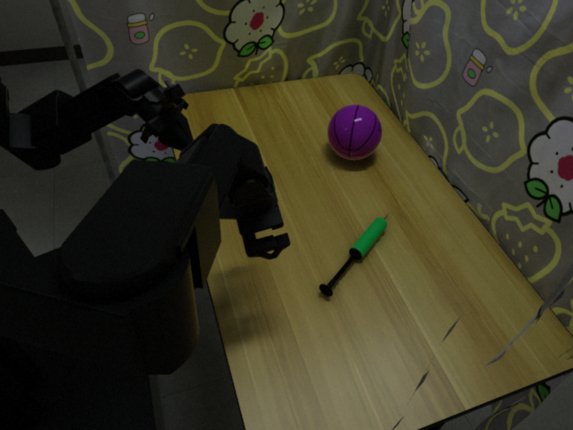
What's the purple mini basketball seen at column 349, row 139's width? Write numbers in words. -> One hundred twenty-eight millimetres
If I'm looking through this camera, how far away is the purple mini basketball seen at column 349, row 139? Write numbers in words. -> One thousand fifty-five millimetres
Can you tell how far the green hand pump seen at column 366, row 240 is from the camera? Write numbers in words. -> Nine hundred twenty-nine millimetres
